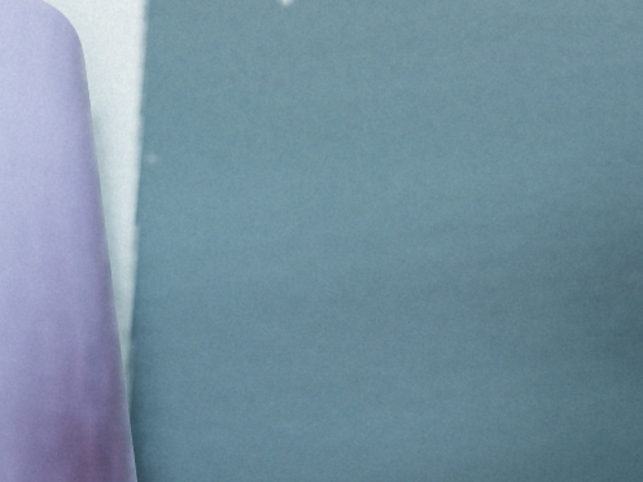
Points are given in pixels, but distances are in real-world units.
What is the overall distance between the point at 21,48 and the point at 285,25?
3.9 centimetres

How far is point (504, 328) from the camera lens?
10.9cm

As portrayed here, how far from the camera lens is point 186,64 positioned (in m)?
0.120

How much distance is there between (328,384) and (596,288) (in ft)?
0.108

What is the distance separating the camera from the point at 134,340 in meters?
0.106

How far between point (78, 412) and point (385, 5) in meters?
0.068

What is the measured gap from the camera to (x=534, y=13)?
12.6 cm

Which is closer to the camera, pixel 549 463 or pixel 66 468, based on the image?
pixel 66 468

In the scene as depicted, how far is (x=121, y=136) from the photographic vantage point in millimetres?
115

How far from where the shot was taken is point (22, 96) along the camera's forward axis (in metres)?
0.091

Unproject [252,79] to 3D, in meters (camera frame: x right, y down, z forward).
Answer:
(-0.008, -0.020, 0.120)

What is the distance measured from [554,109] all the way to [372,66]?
23 mm

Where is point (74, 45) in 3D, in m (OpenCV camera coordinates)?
(-0.025, -0.020, 0.101)

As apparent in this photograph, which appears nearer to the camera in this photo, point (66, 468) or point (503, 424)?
point (66, 468)

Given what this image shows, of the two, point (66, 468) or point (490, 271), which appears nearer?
point (66, 468)

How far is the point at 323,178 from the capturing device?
0.377 ft

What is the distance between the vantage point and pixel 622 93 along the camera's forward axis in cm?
12.2

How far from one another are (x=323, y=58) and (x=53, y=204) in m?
0.045

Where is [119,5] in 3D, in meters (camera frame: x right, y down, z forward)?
(-0.025, -0.029, 0.123)

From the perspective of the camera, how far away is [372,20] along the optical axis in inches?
4.88

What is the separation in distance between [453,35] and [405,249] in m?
0.030
